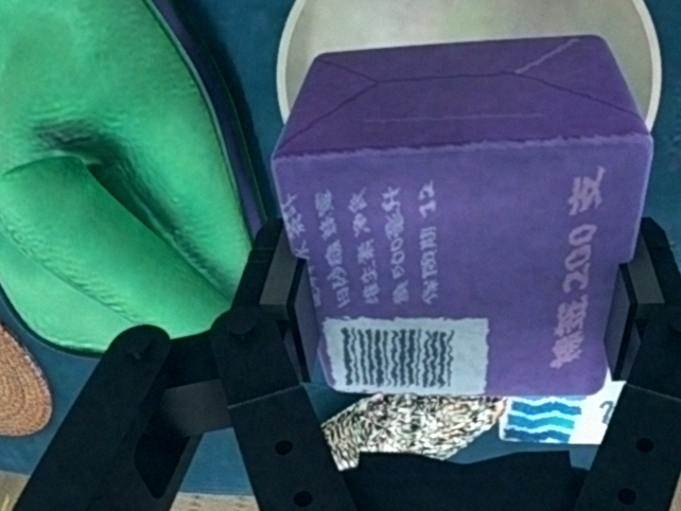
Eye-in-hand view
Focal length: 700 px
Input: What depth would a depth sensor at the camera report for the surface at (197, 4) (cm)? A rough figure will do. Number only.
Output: 26
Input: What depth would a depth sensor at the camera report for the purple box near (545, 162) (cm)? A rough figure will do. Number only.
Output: 11
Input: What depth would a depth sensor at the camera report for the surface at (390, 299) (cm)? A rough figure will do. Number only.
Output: 14
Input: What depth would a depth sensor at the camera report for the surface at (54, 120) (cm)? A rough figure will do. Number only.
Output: 26
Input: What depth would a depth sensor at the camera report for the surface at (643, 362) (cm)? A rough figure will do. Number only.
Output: 11
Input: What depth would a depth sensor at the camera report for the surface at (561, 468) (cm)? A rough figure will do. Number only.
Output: 10
